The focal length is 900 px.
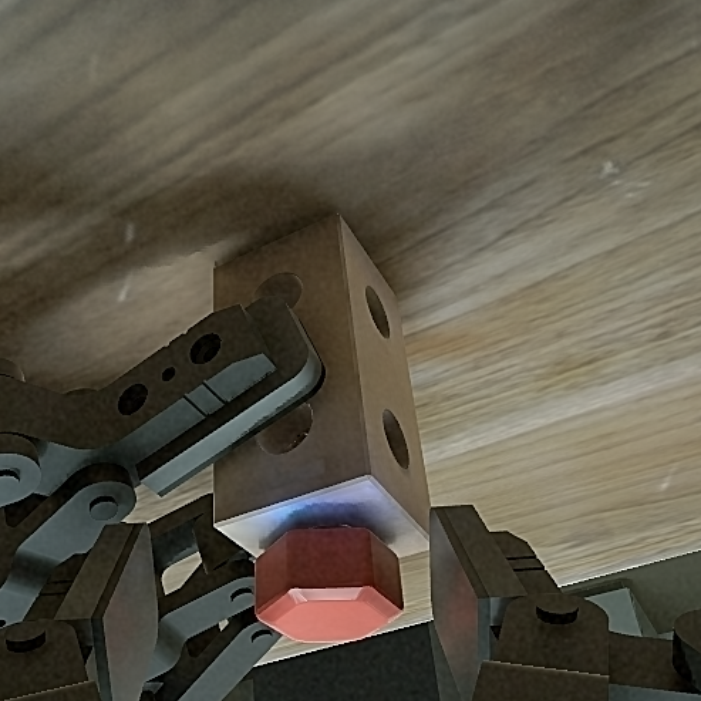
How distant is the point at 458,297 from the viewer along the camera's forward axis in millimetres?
205

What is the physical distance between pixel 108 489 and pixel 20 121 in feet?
0.219

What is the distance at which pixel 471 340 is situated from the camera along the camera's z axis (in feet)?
0.713

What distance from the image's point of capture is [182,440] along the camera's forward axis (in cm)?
15.5

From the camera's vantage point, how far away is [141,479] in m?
0.154

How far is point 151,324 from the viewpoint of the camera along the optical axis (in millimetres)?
202

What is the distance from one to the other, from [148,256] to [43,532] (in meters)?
0.062

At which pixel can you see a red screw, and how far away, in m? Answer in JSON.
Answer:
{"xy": [350, 596], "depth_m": 0.142}

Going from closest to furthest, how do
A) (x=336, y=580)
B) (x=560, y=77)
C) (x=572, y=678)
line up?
(x=572, y=678)
(x=336, y=580)
(x=560, y=77)

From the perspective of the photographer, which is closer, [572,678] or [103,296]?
[572,678]

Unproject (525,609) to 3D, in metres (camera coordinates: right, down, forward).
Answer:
(0.022, 0.032, 0.112)

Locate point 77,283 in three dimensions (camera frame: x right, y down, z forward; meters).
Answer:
(-0.058, -0.014, 0.189)

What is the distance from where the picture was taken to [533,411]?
24.3cm

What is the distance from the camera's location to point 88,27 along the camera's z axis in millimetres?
146

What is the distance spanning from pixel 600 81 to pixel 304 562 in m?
0.098

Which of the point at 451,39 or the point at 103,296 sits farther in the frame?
the point at 103,296

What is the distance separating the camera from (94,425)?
155mm

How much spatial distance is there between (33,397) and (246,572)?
0.060 m
